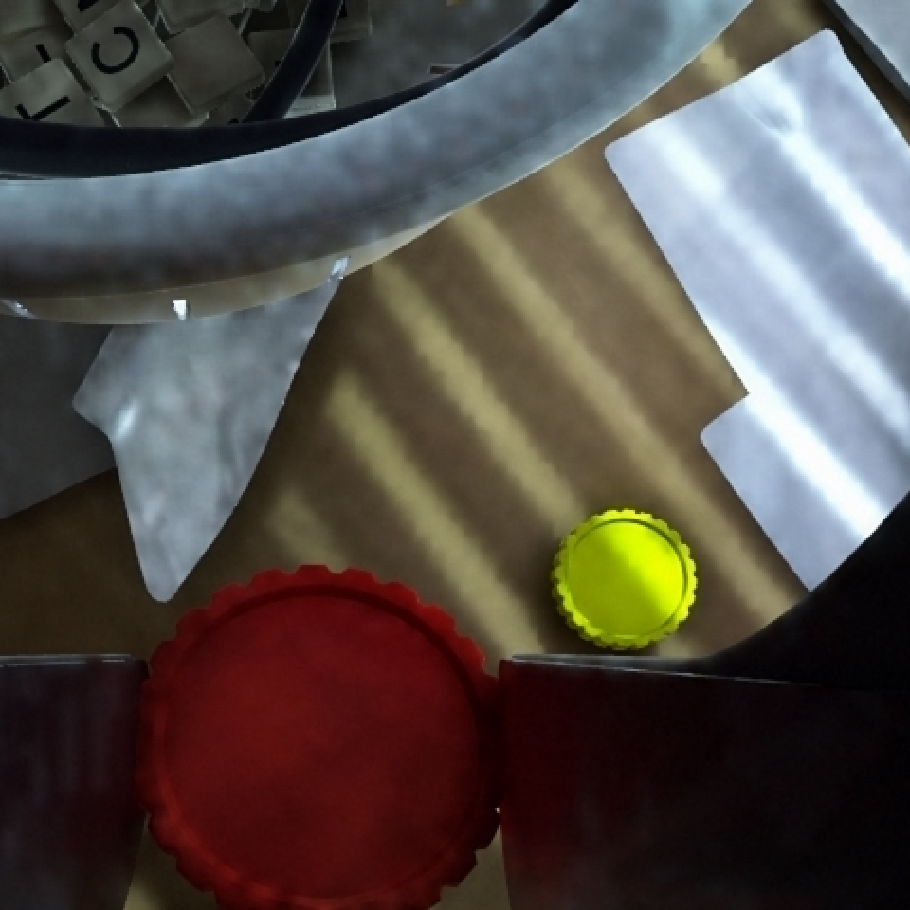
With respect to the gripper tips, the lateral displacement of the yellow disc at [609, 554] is 5.7 cm to the right.
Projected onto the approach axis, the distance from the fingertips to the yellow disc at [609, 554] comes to 15.3 cm.
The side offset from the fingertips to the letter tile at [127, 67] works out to 5.3 cm to the left.
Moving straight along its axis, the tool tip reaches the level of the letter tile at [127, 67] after 20.4 cm.
